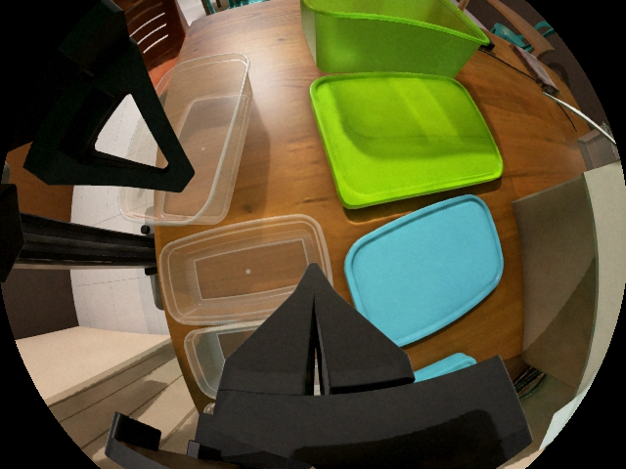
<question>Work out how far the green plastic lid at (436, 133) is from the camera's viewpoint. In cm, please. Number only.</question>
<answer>20.0</answer>
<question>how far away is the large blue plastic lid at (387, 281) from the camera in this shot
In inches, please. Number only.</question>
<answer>7.4</answer>
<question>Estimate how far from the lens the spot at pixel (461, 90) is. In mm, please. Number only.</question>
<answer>211</answer>
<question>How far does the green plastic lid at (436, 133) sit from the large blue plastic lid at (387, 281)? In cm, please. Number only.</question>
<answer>17.3</answer>
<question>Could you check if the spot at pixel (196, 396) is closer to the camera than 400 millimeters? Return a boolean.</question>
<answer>true</answer>
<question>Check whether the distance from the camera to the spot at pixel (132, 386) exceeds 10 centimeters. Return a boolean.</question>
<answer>true</answer>
